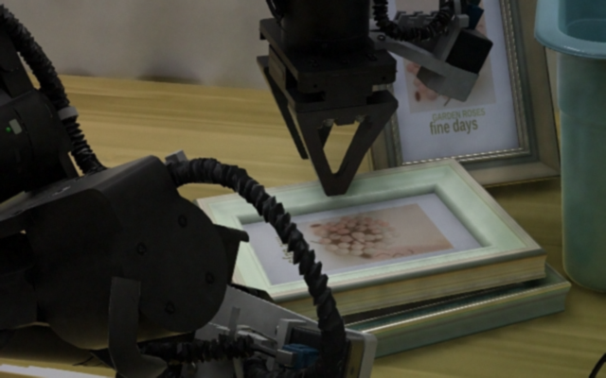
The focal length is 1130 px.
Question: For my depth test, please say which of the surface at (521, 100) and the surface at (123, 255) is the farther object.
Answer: surface at (521, 100)

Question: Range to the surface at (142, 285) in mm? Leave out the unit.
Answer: 441

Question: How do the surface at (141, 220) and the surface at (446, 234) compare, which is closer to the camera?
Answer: surface at (141, 220)

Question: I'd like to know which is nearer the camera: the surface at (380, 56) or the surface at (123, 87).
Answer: surface at (380, 56)

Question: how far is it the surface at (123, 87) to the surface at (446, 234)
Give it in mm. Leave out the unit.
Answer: 449

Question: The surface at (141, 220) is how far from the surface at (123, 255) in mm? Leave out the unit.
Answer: 18

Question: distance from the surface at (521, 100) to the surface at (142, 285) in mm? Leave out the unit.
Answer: 483

